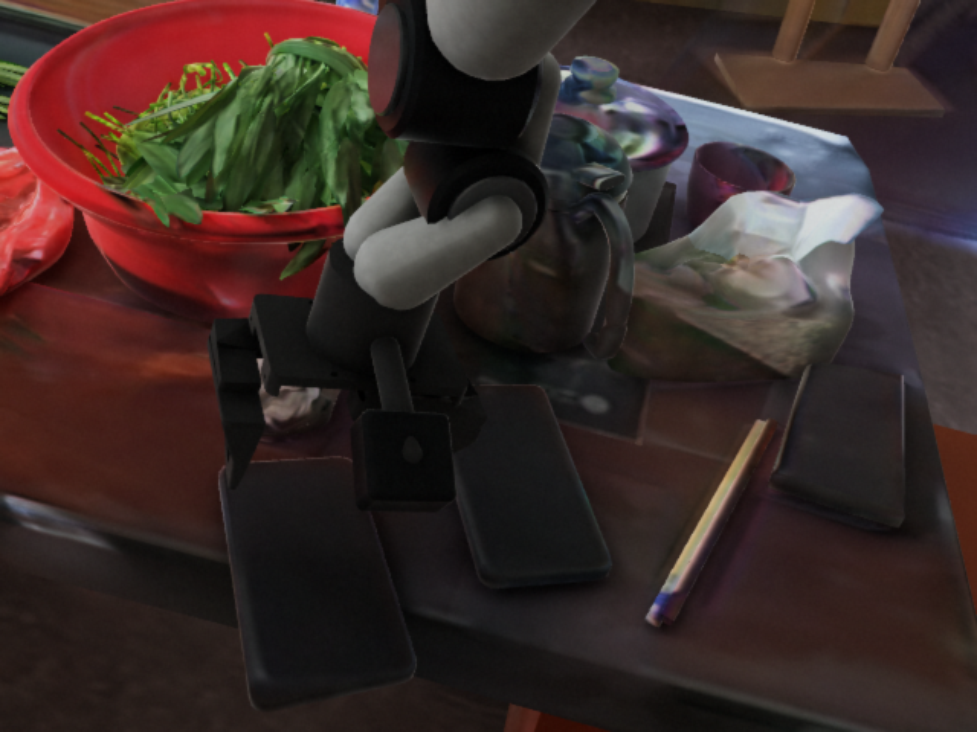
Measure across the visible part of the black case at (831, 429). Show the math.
Actual size ≈ 8.0 cm
Edges: (789, 417), (903, 452)
Size in pixels = sqrt((903 - 789)^2 + (452 - 417)^2) = 119 px
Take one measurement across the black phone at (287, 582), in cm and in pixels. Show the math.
Actual size ≈ 8.3 cm
Edges: (233, 590), (388, 568)
Size in pixels = sqrt((388 - 233)^2 + (590 - 568)^2) = 157 px
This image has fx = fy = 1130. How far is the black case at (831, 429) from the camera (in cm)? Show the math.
Distance = focal length * actual size / size in pixels = 1130 * 8.0 / 119 = 76.0 cm
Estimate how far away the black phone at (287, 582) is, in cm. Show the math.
Distance = focal length * actual size / size in pixels = 1130 * 8.3 / 157 = 59.7 cm
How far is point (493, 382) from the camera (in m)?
0.788
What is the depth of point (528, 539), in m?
0.651
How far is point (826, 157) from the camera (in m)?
1.169
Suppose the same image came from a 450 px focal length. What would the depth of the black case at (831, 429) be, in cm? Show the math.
Distance = focal length * actual size / size in pixels = 450 * 8.0 / 119 = 30.3 cm
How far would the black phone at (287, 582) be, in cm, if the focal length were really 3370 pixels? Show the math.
Distance = focal length * actual size / size in pixels = 3370 * 8.3 / 157 = 178.2 cm
